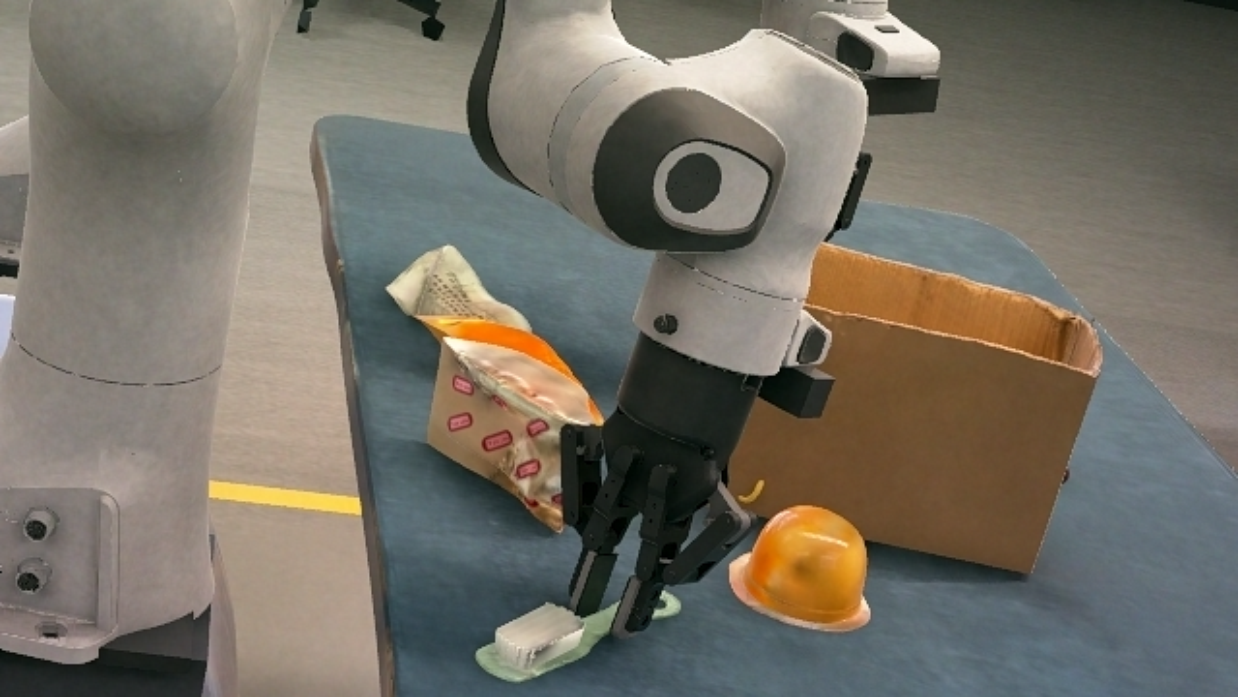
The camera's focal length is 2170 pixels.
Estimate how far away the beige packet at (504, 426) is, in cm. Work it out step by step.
Real span ≈ 8.5 cm
Edge pixels: (489, 479), (526, 354)
Apparent span = √((526 - 489)² + (479 - 354)²) = 130 px
Depth = focal length × real span / apparent span = 2170 × 8.5 / 130 = 141.9 cm
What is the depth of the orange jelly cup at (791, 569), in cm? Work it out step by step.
Real span ≈ 8.9 cm
Edge pixels: (729, 569), (866, 569)
Apparent span = 866 - 729 = 137 px
Depth = focal length × real span / apparent span = 2170 × 8.9 / 137 = 141.0 cm
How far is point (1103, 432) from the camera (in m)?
1.746
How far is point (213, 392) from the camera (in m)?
1.134
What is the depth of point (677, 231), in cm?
111.7
